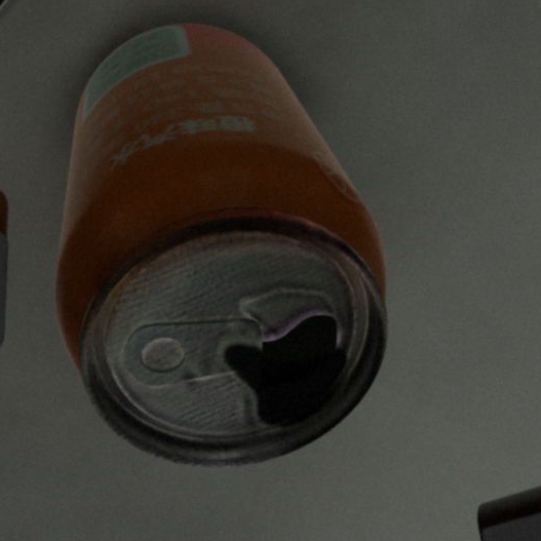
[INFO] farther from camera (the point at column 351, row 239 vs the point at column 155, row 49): point at column 155, row 49
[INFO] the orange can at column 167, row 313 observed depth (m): 0.13
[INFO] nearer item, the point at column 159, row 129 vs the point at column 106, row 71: point at column 159, row 129
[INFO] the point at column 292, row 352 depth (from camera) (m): 0.14
